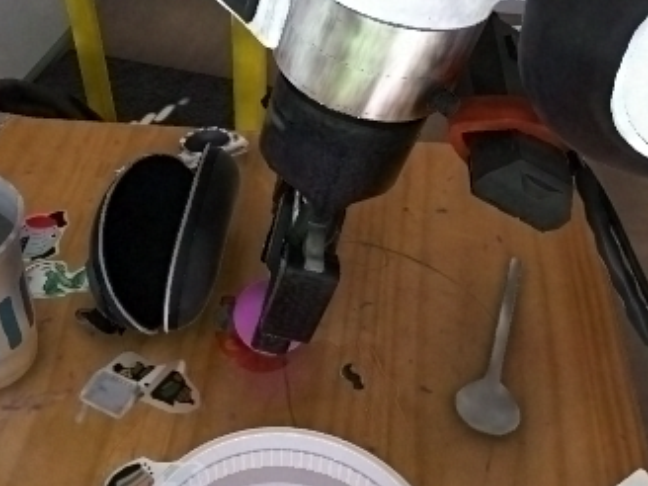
Can you estimate how far the black case at pixel 161,247 is from the surface at 281,382?
A. 15 cm
B. 2 cm
C. 4 cm
D. 8 cm
A.

From the camera's point of view, which is nearer: the surface at 603,129 or the black case at pixel 161,247?
A. the surface at 603,129
B. the black case at pixel 161,247
A.

How far is the surface at 463,275 from where the picture was taken?
A. 115 cm
B. 228 cm
C. 58 cm
C.

Which is further into the scene, the surface at 461,245 or the surface at 101,267?
A. the surface at 101,267
B. the surface at 461,245
B.

Measure the straight-line distance from the surface at 370,301 to the surface at 133,206.
A. 10 cm
B. 14 cm
C. 19 cm
C.

From the camera, how far is the surface at 370,301?
A. 56 cm
B. 28 cm
A.

Say the depth of the surface at 133,206.
A. 59 cm
B. 30 cm
C. 119 cm
A.

